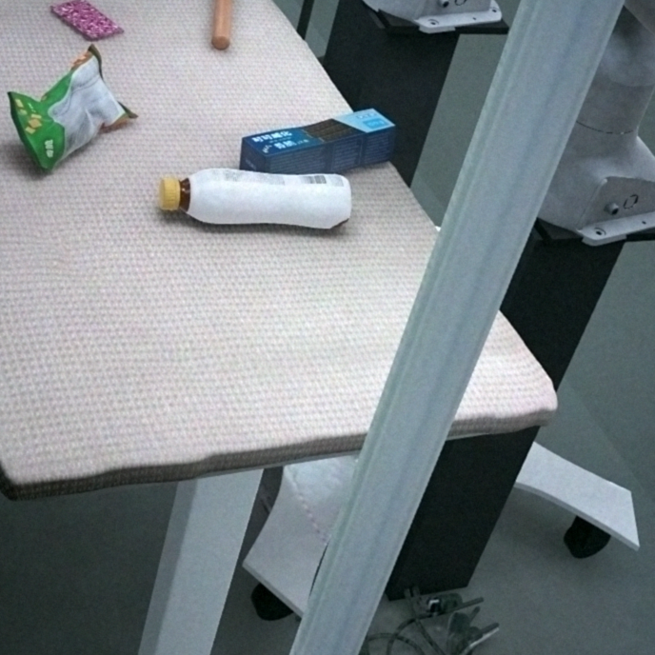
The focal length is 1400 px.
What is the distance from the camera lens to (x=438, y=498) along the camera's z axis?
2.033 meters

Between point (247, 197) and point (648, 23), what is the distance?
0.483m

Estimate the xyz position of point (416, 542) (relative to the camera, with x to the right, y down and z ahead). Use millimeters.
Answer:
(133, 320, 2091)

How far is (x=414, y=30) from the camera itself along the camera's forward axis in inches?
81.21

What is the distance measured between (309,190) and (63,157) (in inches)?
11.26

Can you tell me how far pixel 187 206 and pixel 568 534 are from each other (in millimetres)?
1049

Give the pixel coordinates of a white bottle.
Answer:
(205, 201)

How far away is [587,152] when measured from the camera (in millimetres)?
1687

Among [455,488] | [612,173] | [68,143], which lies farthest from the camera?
[455,488]

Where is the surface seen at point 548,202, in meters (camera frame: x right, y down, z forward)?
(0.274, -0.155, 1.732)

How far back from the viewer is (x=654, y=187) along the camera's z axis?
1.767 metres

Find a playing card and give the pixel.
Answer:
(75, 14)

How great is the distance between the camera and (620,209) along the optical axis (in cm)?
176.1

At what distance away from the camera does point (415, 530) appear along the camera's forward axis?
2.079 m

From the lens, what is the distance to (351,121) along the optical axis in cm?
174.0

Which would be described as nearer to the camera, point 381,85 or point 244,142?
point 244,142

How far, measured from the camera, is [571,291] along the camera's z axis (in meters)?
1.822

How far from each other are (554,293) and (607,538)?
0.660 m

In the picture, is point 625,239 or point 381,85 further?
point 381,85
